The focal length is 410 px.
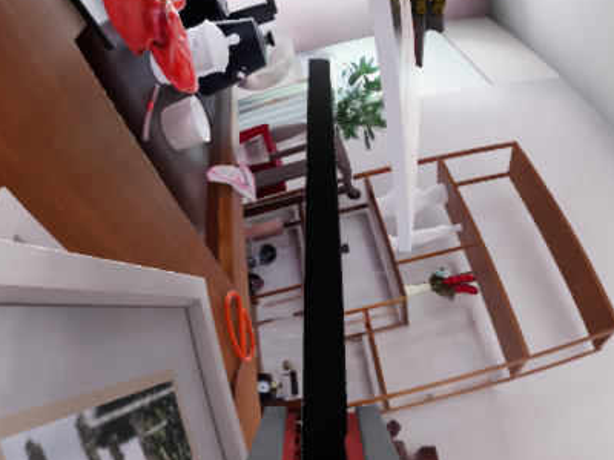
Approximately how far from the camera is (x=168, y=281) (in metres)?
0.233

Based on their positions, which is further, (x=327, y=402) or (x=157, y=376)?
(x=157, y=376)

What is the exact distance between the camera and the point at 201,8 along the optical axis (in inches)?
26.13

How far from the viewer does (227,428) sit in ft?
0.840

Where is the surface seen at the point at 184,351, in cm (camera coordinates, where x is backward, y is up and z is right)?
(-25.1, -7.8, -8.1)

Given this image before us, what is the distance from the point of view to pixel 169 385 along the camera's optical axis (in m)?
0.216

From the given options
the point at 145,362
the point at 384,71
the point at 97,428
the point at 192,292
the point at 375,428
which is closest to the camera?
the point at 375,428

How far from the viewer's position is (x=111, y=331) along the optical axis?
0.585 ft

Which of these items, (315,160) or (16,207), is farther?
(16,207)

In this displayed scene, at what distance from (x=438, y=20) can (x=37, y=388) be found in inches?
18.87

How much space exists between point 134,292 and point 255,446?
5.78 inches

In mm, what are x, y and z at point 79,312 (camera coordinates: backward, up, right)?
(-159, -33, -101)

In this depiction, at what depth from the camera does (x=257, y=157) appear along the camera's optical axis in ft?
2.614

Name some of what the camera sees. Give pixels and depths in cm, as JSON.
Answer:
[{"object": "orange scissors", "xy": [240, 353], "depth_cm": 47.3}]

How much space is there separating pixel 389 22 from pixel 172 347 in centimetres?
22.6

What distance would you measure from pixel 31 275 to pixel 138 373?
0.299 ft

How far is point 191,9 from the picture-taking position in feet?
2.168

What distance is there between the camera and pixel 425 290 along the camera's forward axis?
1567 millimetres
